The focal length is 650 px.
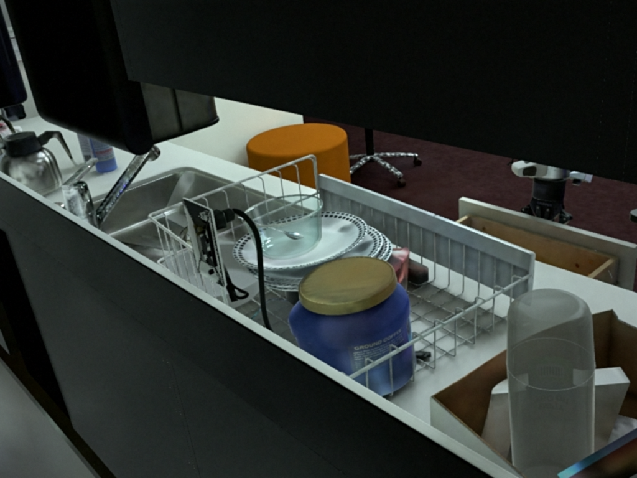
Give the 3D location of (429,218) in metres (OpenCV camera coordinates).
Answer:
(0.207, -0.038, 1.221)

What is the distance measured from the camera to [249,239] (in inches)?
51.87

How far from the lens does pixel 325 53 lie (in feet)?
1.92

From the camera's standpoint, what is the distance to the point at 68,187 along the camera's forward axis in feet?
4.72

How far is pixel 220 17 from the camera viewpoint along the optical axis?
686mm

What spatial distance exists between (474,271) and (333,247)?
263 mm

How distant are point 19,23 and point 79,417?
128.1cm

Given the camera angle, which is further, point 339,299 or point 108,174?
point 108,174

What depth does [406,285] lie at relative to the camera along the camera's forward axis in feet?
4.00

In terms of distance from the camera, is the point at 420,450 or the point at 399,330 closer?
the point at 420,450

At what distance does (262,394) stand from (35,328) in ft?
4.99

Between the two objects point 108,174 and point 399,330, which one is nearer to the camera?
point 399,330

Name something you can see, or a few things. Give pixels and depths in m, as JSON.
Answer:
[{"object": "silver coffee pot", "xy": [22, 147], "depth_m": 1.879}, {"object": "white wire dish rack", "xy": [441, 236], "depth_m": 1.226}]

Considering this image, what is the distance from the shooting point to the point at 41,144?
1.93m

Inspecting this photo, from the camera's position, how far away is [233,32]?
0.68 m

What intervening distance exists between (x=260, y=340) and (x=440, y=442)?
0.30 metres

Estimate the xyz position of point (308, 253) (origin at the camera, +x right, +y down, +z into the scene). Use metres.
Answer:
(-0.019, 0.026, 1.234)

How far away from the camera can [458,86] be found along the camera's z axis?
1.612 ft
